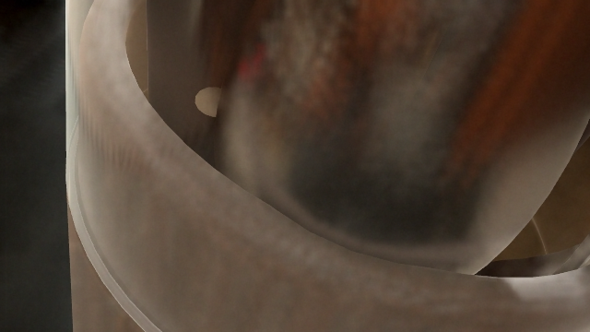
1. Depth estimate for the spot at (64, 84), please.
~29.8 centimetres.
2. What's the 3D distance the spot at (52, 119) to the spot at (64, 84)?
~3.2 centimetres.
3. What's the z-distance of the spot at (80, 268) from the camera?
~8.6 centimetres.
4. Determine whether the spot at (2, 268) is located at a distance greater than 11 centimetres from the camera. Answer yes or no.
Yes.
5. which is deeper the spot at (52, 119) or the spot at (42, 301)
The spot at (52, 119).
